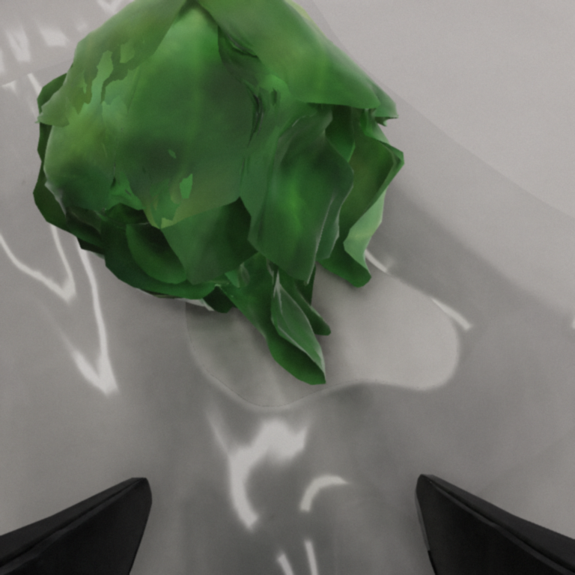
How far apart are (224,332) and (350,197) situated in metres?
0.09

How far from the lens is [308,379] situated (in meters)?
0.13

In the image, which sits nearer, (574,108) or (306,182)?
(306,182)

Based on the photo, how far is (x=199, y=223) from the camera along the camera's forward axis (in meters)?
0.10

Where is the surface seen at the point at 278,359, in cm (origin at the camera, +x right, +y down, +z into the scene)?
(-0.3, 2.4, 13.5)

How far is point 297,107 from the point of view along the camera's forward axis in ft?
0.35

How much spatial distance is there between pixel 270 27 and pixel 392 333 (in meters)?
0.12

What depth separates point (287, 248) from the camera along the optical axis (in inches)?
4.08

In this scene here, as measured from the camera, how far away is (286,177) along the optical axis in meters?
0.12

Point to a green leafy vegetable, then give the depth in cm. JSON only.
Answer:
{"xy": [188, 142], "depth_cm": 10.9}

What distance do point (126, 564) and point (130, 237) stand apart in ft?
0.32

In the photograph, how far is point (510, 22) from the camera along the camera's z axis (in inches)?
10.79

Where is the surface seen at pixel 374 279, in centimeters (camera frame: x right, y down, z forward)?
(4.0, -0.4, 18.4)

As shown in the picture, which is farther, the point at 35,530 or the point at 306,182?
the point at 306,182

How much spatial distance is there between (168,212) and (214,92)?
3.8 centimetres

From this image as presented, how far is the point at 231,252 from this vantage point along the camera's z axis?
107 millimetres

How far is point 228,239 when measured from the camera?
0.11 meters

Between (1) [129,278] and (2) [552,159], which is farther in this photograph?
(2) [552,159]
